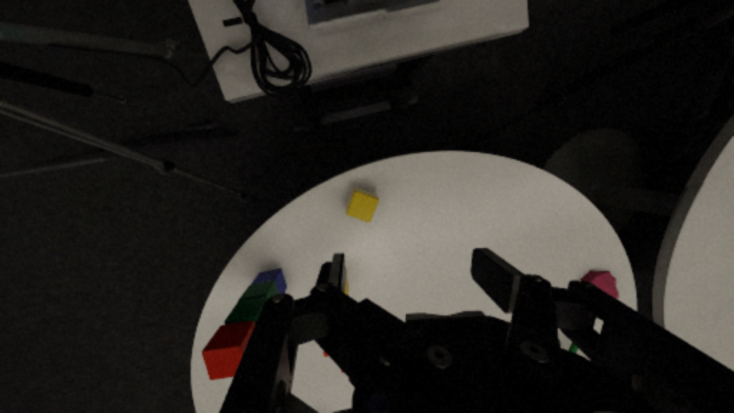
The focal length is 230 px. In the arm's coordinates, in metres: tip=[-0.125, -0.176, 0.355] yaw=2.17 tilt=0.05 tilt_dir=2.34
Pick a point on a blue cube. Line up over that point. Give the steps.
Blue cube: pixel (267, 274)
Where the gripper would land: (364, 189)
Gap right in the image ≈ -0.207 m
Gap up in the image ≈ -0.171 m
Image right, in the arm's axes = (cos(yaw), sin(yaw)) = (cos(2.17), sin(2.17)) = (-0.564, 0.826)
Image up, in the arm's axes = (-sin(yaw), cos(yaw)) = (-0.826, -0.564)
Move = gap right × image right + gap up × image up = -0.207 × (-0.564, 0.826) + (-0.171) × (-0.826, -0.564) = (0.258, -0.075) m
Target = tip + move = (-0.125, -0.176) + (0.258, -0.075) = (0.133, -0.251) m
Distance to move = √(0.258² + (-0.075)²) = 0.269 m
Already lined up (within 0.02 m)? 0.269 ≥ 0.02, so no
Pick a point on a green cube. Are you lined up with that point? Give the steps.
Green cube: pixel (265, 286)
Where the gripper would land: (364, 189)
Gap right in the image ≈ -0.193 m
Gap up in the image ≈ -0.166 m
Image right, in the arm's axes = (cos(yaw), sin(yaw)) = (cos(2.17), sin(2.17)) = (-0.564, 0.826)
Image up, in the arm's axes = (-sin(yaw), cos(yaw)) = (-0.826, -0.564)
Move = gap right × image right + gap up × image up = -0.193 × (-0.564, 0.826) + (-0.166) × (-0.826, -0.564) = (0.246, -0.066) m
Target = tip + move = (-0.125, -0.176) + (0.246, -0.066) = (0.121, -0.242) m
Distance to move = √(0.246² + (-0.066)²) = 0.255 m
Lined up (within 0.02 m)? 0.255 ≥ 0.02, so no
